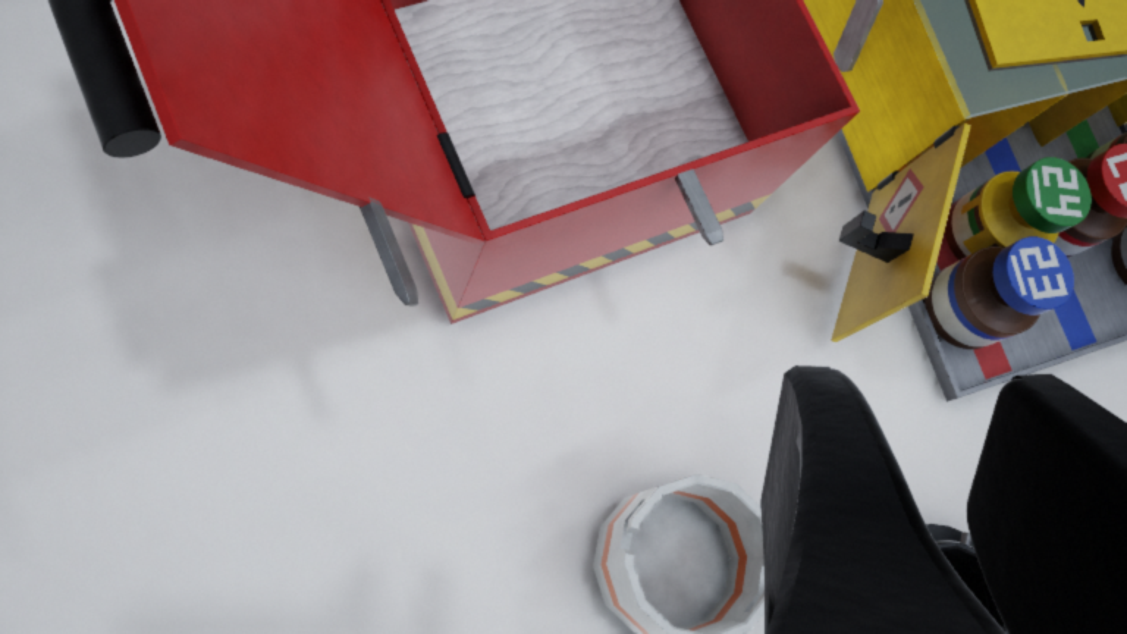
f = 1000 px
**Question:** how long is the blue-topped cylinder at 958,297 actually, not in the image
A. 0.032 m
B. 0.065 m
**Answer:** B

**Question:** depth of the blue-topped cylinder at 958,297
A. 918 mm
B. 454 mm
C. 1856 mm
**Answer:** B

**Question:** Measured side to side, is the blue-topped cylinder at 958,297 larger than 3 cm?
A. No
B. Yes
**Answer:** B

